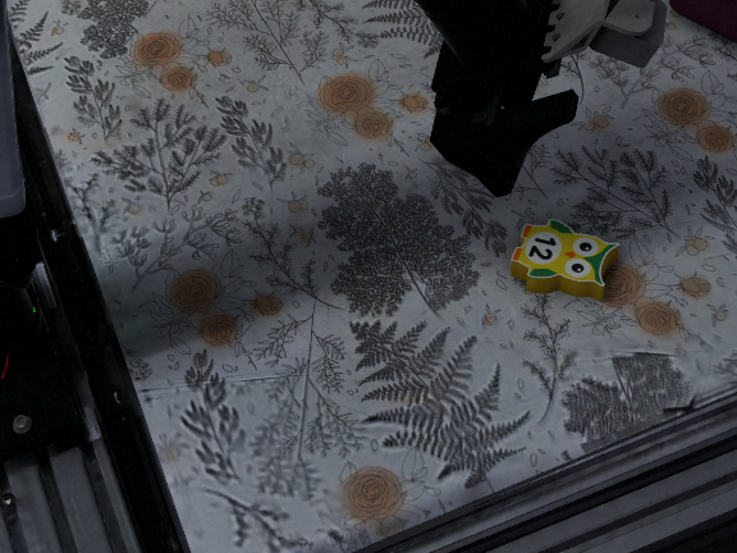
Give me the range from the camera to the yellow owl block at <575, 264>. I need it in cm.

104.4cm.

The spot at pixel <108, 80> is how far from the camera in cm?

It's roughly 122.1cm from the lens.

What depth does the camera see the spot at pixel <712, 155> at in cm?

That's 112.0cm.

Give me the direct distance from the yellow owl block at <575, 264> to the spot at pixel <108, 80>. I need it in cm.

Roughly 43.2cm in a straight line.

Where along the depth axis is the spot at pixel <233, 181>, counting from the camera in cm?

Close to 114.2cm.

Find the distance between the spot at pixel <223, 151> and the camera. I need it in cm.

The spot at pixel <223, 151> sits about 116.2cm away.

